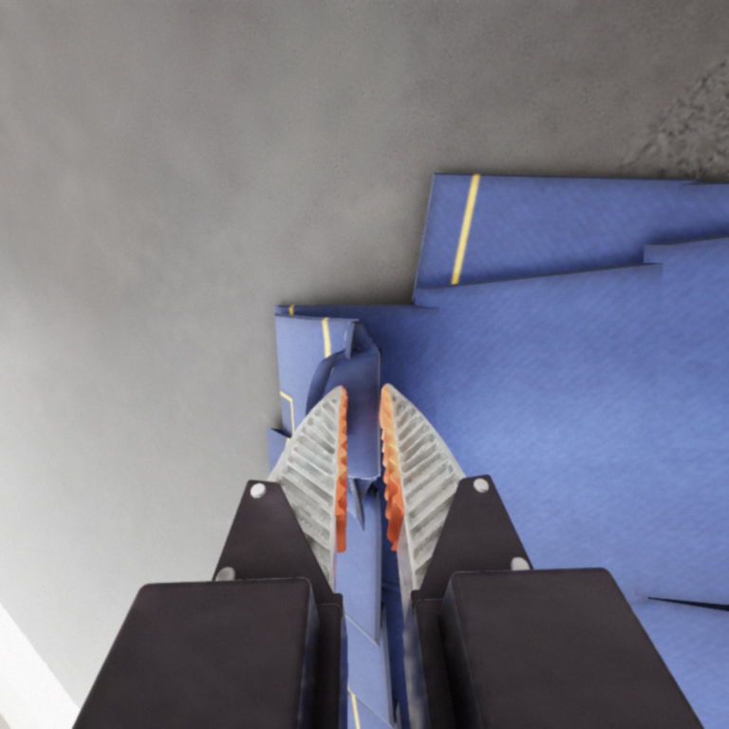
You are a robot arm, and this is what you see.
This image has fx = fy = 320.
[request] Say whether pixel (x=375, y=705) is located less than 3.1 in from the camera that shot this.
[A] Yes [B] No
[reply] B
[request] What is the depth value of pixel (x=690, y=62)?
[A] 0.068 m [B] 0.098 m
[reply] B
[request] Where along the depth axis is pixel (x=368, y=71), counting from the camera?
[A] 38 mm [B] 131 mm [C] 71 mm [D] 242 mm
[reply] B
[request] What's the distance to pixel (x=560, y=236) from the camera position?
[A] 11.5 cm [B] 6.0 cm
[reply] A
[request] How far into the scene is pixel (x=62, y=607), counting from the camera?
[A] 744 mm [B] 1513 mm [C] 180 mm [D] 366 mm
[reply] D
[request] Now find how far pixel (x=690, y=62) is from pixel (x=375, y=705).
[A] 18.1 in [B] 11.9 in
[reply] B
